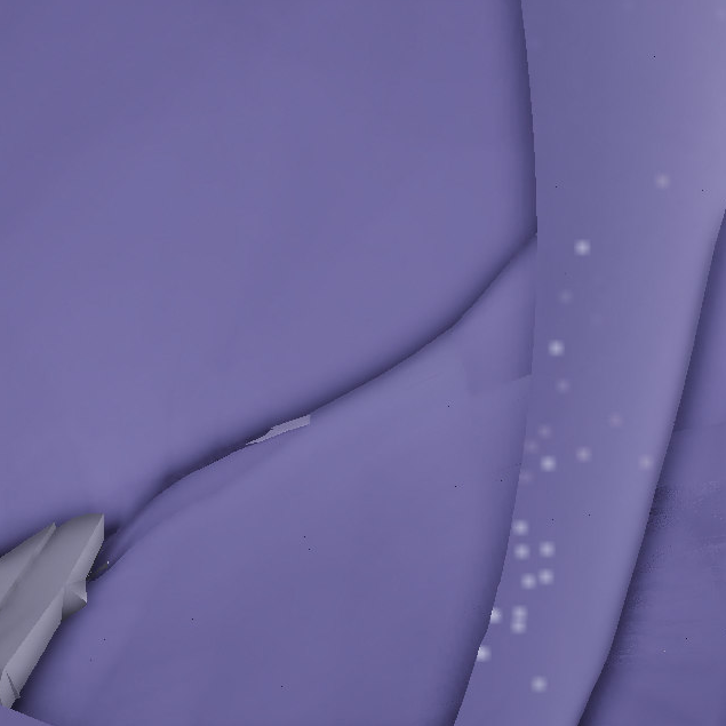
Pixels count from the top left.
Prompt: what depth is pixel (724, 4) at
Answer in a sentence.
Response: The distance from the camera to pixel (724, 4) is 1.2 inches.

Prompt: how far pixel (630, 619) from pixel (724, 4)
Answer in a sentence.
Response: The distance of pixel (630, 619) from pixel (724, 4) is about 1.0 inches.

Prompt: Distance of pixel (407, 532) from the lens? Answer in a sentence.
Response: Relative to the camera, pixel (407, 532) sits at a depth of 1.3 inches.

Prompt: Compute the depth of pixel (446, 60) in camera coordinates. Answer in a sentence.
Response: The camera sees pixel (446, 60) at a depth of 1.7 inches.

